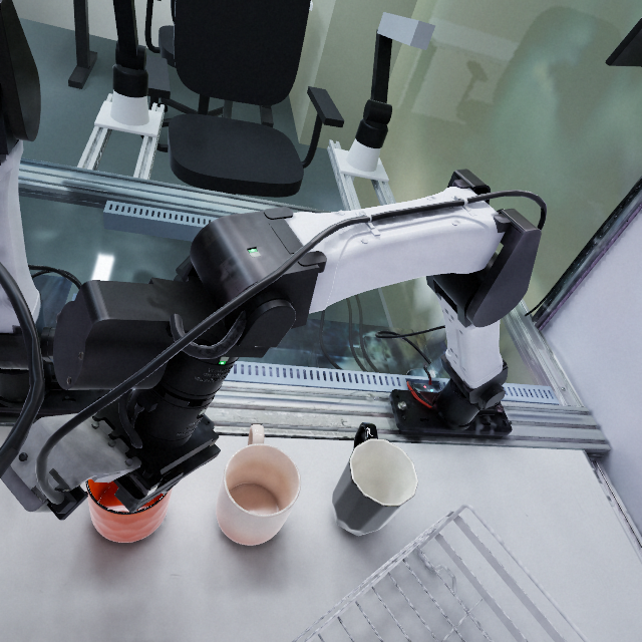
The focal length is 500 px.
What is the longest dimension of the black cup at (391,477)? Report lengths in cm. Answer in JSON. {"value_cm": 12.2}
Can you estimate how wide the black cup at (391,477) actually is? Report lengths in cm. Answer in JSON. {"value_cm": 8.4}
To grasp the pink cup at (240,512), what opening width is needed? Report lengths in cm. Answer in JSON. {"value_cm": 8.8}
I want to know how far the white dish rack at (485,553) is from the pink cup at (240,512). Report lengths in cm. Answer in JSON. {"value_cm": 27.2}
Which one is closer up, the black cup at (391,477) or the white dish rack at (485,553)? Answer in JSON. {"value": "white dish rack"}
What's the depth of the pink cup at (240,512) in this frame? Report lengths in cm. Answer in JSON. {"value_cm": 53.0}
